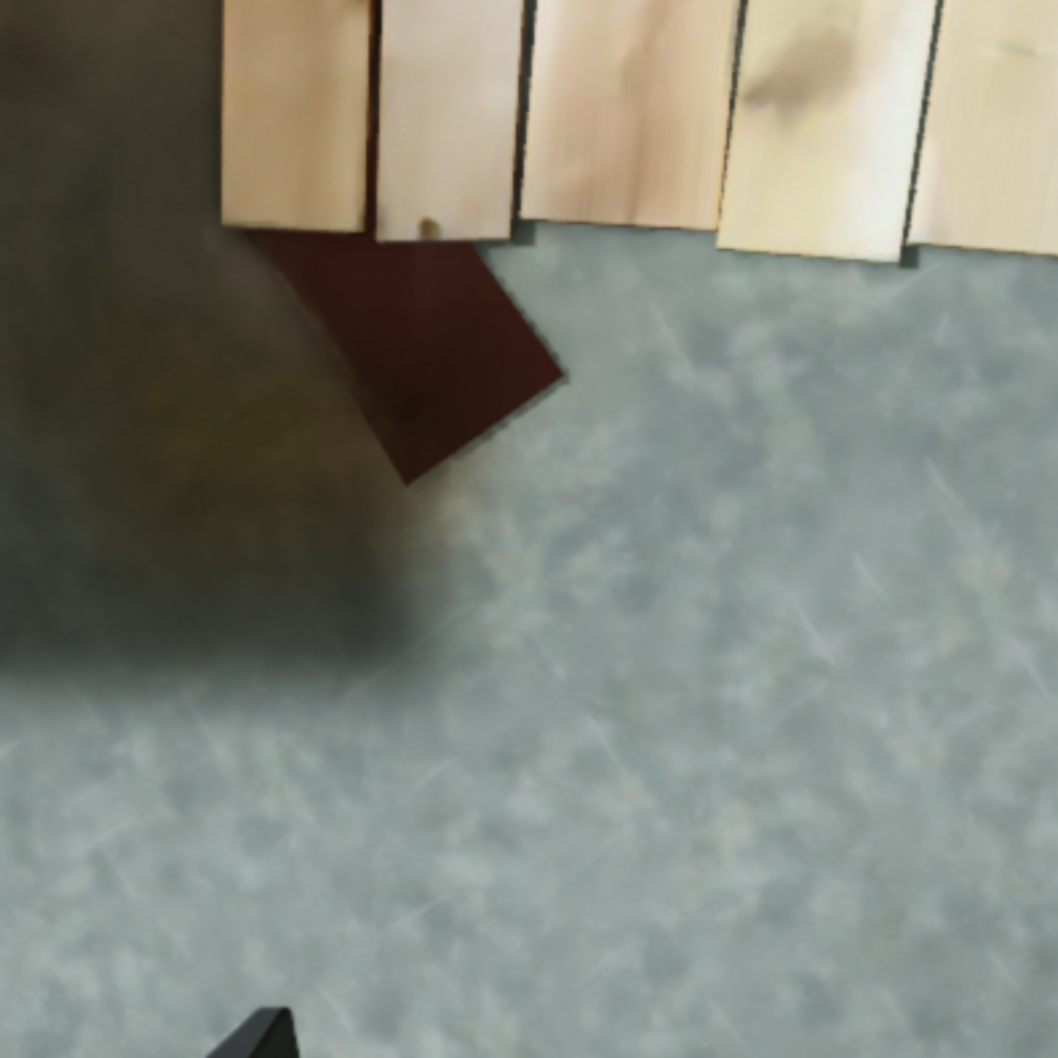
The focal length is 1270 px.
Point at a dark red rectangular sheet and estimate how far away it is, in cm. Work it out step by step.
Pixel: (394, 300)
Edge pixels: (323, 347), (469, 243)
Span in pixels = √((469 − 323)² + (347 − 243)²) = 179 px
True span ≈ 6.5 cm
Distance = focal length × true span / span in pixels = 1270 × 6.5 / 179 = 46.1 cm
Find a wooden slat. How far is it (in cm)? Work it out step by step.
Pixel: (439, 86)
Edge pixels: (382, 7), (526, 11)
Span in pixels = √((526 − 382)² + (11 − 7)²) = 144 px
True span ≈ 5.1 cm
Distance = focal length × true span / span in pixels = 1270 × 5.1 / 144 = 45.0 cm
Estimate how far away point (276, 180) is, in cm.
45.1
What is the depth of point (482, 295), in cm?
45.0
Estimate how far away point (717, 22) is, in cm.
42.8
